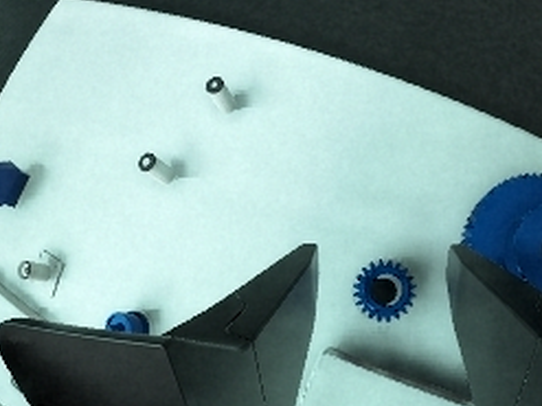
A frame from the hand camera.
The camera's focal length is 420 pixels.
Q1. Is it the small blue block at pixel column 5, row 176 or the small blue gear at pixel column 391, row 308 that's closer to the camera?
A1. The small blue gear.

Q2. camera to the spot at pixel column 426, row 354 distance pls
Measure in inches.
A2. Around 5.4 in.

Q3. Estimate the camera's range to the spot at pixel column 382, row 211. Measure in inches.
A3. Around 6.0 in.

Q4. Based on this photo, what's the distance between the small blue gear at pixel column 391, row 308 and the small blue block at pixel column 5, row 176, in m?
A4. Around 0.183 m.

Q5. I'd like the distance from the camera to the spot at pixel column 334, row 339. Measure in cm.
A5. Around 14.6 cm.

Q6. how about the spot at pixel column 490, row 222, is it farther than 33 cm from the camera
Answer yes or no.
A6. No.

